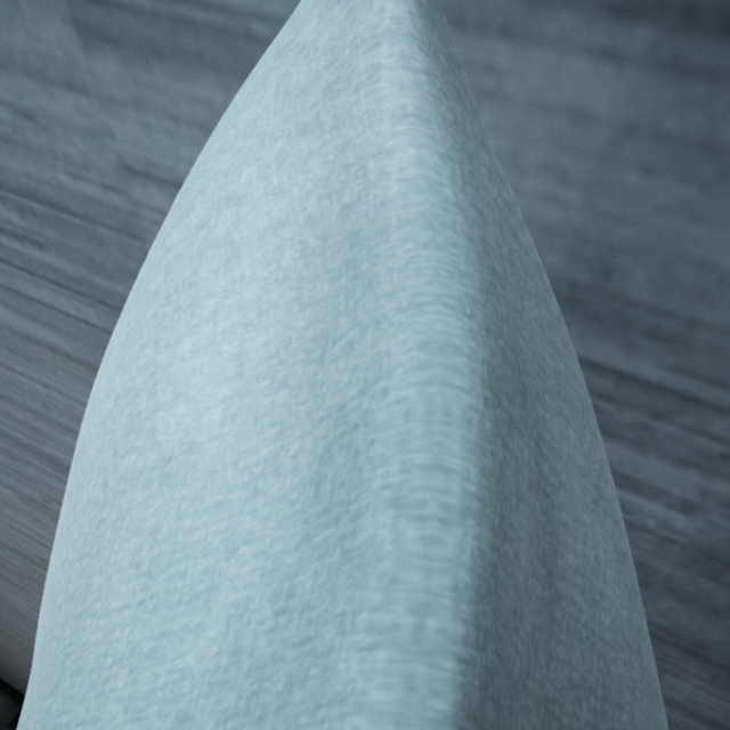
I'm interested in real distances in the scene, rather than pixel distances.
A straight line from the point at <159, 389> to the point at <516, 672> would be 8.8 centimeters long.
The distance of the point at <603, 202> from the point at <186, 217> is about 29.9 centimeters.
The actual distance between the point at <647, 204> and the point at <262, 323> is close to 32.1 centimeters.
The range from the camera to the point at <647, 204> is 40.7 centimeters.
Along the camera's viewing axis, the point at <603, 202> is 41.9 centimeters out.
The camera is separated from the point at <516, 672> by 9.9 centimeters.
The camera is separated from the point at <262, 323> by 14.2 centimeters.
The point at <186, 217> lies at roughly 17.8 centimeters from the camera.
